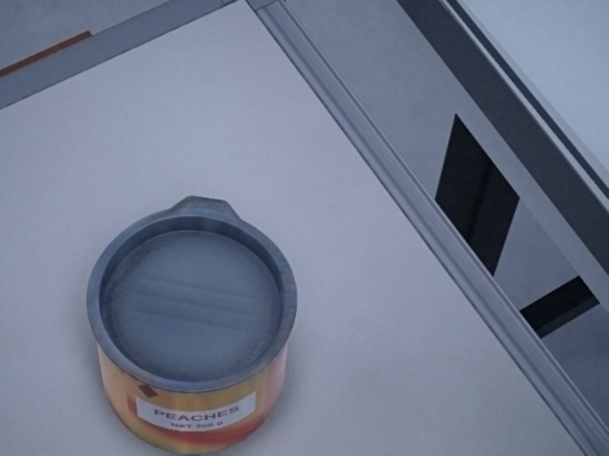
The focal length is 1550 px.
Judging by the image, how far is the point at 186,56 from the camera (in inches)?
24.49

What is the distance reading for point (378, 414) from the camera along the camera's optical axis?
55.0 cm

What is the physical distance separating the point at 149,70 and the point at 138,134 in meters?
0.030

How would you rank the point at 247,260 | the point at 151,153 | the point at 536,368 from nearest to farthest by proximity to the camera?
1. the point at 247,260
2. the point at 536,368
3. the point at 151,153

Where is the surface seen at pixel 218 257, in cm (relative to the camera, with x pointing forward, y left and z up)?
(52.2, 2.9, -1.0)

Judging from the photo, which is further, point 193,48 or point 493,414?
point 193,48

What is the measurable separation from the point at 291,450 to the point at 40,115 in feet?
0.554

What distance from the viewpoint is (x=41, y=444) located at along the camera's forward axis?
53.8 cm

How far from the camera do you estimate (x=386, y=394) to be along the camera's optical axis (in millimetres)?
554

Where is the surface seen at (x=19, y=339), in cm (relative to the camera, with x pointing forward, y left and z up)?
(55.7, 10.2, -4.0)

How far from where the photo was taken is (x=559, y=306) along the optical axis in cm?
117.5

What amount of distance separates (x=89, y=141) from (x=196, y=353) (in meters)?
0.131

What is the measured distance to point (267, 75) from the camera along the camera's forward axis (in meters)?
0.619

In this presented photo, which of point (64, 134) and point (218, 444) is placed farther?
point (64, 134)

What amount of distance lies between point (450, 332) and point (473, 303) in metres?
0.015

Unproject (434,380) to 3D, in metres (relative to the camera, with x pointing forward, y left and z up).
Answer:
(0.557, -0.047, -0.055)

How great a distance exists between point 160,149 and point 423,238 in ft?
0.352

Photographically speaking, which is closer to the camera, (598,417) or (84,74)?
(598,417)

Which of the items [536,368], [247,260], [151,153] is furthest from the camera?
[151,153]

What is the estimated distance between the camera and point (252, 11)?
635mm

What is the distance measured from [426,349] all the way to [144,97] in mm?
152

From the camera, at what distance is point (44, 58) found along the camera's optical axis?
617 millimetres

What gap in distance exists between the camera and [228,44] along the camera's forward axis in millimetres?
626
